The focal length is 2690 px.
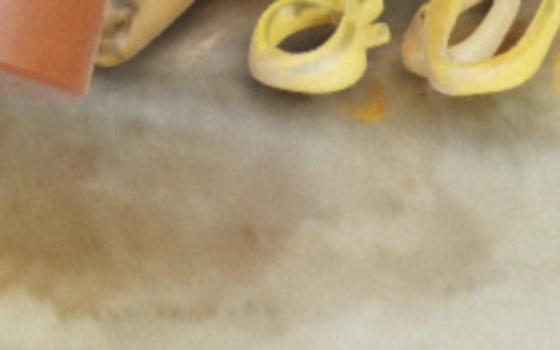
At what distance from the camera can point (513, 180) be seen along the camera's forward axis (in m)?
0.921

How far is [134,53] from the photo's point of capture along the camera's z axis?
1008mm

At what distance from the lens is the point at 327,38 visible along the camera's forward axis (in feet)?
3.264

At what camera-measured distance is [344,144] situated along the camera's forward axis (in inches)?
37.65

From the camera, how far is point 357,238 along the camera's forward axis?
94.2cm

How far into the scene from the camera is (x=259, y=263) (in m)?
0.959

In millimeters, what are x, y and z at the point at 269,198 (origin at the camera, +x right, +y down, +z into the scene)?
(-4, 9, 964)

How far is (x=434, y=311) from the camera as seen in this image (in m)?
0.919

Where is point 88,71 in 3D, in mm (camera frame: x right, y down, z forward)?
(-48, -26, 679)

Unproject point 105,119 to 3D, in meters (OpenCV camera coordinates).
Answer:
(-0.065, -0.021, 1.005)

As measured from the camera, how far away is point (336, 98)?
965mm

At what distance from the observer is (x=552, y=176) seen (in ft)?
2.998
